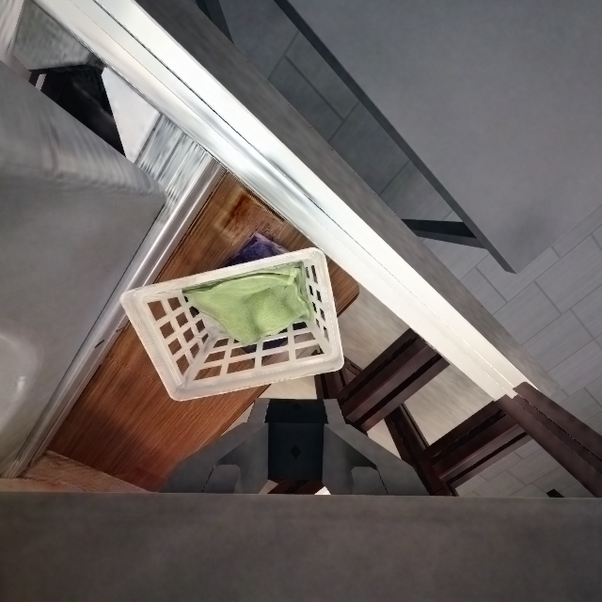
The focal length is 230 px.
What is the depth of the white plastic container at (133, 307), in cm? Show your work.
Actual size ~ 15.1 cm
Opposite edges: (144, 348), (334, 306)
Apparent size = sqrt((334 - 144)**2 + (348 - 306)**2) = 195 px
Distance = focal length * actual size / apparent size = 230 * 15.1 / 195 = 17.8 cm
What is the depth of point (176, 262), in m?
0.225
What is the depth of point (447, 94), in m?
0.290
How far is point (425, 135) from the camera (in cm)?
30.5
